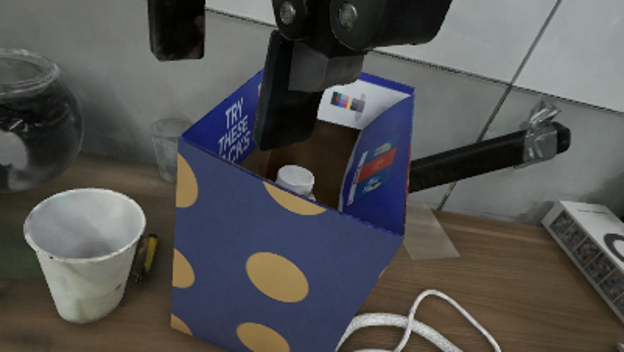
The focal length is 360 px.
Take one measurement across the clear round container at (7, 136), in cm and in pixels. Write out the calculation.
Physical size ≈ 18.8 cm
Edges: (7, 46), (7, 192)
Size in the image = 192 - 46 = 146 px
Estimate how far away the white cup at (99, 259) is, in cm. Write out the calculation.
Physical size ≈ 12.0 cm
Edges: (69, 190), (118, 302)
Size in the image = sqrt((118 - 69)^2 + (302 - 190)^2) = 122 px
Depth = focal length * physical size / size in the image = 360 * 12.0 / 122 = 35.4 cm
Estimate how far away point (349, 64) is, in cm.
9.6
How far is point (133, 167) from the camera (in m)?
0.54
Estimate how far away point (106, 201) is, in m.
0.35
